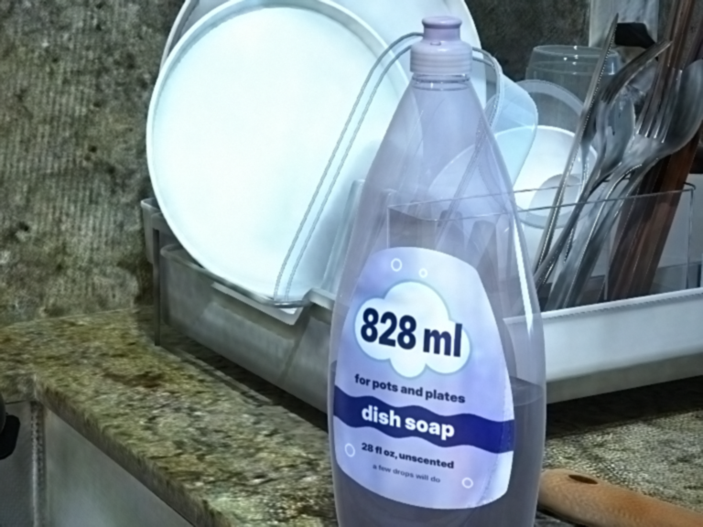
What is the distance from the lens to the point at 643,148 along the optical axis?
3.734 ft

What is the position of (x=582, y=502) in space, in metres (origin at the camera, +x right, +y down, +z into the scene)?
(0.124, 0.128, 1.022)

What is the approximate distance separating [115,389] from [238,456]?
0.155 m

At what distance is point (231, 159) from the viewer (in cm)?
127.7

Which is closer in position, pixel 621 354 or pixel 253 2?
pixel 621 354

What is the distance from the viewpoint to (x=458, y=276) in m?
0.909

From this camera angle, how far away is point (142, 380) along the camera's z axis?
1.278m

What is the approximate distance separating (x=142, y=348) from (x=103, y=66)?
0.213 m

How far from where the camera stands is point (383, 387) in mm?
937

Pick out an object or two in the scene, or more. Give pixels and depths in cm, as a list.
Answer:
- dish soap bottle (458, 371): 91.5 cm
- fork (632, 66): 109.5 cm

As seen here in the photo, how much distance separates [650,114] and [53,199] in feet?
1.574

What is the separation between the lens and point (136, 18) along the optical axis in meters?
1.406

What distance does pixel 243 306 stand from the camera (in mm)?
1239

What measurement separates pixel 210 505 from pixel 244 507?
2.0 centimetres

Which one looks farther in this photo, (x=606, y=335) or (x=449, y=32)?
(x=606, y=335)

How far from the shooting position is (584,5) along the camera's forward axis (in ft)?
5.241

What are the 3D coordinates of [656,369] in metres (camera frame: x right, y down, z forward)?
(0.196, 0.068, 1.228)

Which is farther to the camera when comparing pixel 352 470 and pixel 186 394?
pixel 186 394
